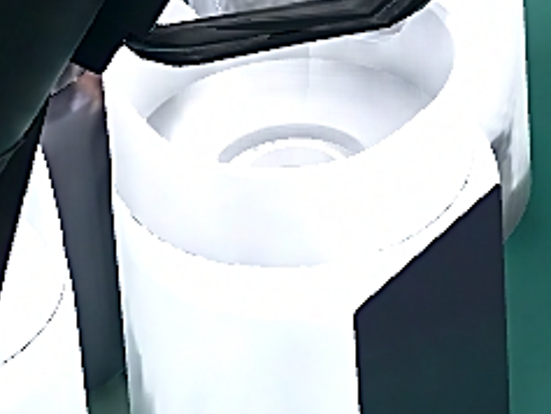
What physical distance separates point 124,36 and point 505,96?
23.85 inches

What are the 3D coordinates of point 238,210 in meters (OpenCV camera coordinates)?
(-0.008, 0.001, 1.070)

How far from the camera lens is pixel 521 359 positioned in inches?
46.85

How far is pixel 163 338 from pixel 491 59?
136 millimetres

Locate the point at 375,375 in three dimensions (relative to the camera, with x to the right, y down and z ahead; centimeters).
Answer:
(2.3, 3.9, 109.7)

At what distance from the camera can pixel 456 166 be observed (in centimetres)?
109.1

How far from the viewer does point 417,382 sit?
1115 mm

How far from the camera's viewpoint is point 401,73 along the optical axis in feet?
3.713

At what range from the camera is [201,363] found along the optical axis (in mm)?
1097

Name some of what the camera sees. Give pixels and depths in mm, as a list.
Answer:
- white housing (366, 405): 1099 mm

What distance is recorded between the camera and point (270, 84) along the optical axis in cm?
113.9

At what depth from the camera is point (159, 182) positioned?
42.43 inches

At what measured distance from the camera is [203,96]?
113.5cm
